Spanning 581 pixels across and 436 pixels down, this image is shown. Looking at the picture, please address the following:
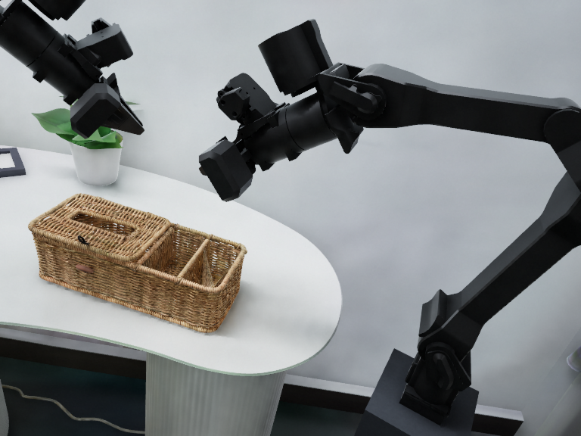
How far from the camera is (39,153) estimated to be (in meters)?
1.075

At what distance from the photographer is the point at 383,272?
1.234 m

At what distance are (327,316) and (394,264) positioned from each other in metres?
0.499

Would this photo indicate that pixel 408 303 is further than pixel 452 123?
Yes

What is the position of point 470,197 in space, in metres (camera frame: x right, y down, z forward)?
(0.441, -0.051, 1.099)

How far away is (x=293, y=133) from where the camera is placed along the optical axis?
1.670 feet

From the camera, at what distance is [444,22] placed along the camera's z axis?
90.2 centimetres

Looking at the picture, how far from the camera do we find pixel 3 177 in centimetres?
95.8

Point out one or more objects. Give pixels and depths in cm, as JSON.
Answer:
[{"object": "tan wicker box", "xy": [57, 257], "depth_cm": 69.3}]

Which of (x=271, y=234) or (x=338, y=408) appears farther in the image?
(x=338, y=408)

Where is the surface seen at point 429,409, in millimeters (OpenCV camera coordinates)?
(194, 268, 625)

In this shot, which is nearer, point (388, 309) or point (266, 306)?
point (266, 306)

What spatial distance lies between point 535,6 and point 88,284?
38.03 inches

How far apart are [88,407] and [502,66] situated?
1.442m

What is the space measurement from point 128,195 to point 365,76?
0.693 metres

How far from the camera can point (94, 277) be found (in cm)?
68.9

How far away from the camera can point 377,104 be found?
45.1 cm

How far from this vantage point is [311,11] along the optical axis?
90.6 centimetres
